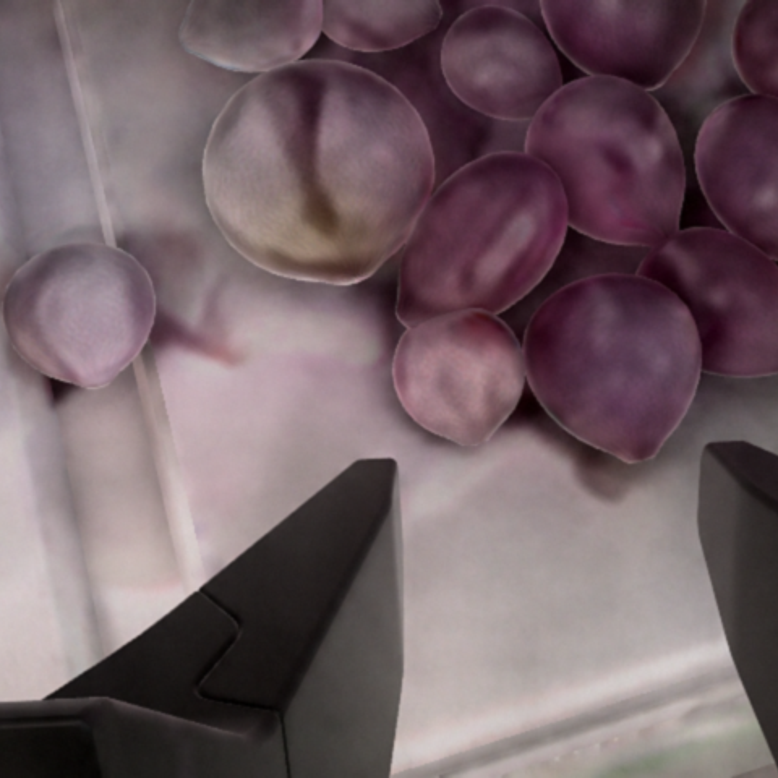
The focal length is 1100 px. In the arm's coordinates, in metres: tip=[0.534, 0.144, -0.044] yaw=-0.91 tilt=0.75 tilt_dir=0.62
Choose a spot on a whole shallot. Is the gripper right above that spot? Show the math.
Whole shallot: at (472, 359)
Spot straight below the gripper: (509, 592)
Offset right in the image ≈ -0.004 m
Offset up in the image ≈ 0.031 m
Image right, in the arm's axes = (cos(yaw), sin(yaw)) = (cos(-0.91), sin(-0.91)) = (0.614, -0.790)
Image up, in the arm's axes = (-sin(yaw), cos(yaw)) = (0.790, 0.614)
Move = offset right × image right + offset up × image up = -0.004 × (0.614, -0.790) + 0.031 × (0.790, 0.614) = (0.022, 0.022) m
New position = tip + move = (0.534, 0.144) + (0.022, 0.022) = (0.556, 0.166) m
Length of the move = √(0.022² + 0.022²) = 0.031 m
Lined up (within 0.02 m)? 0.031 ≥ 0.02, so no
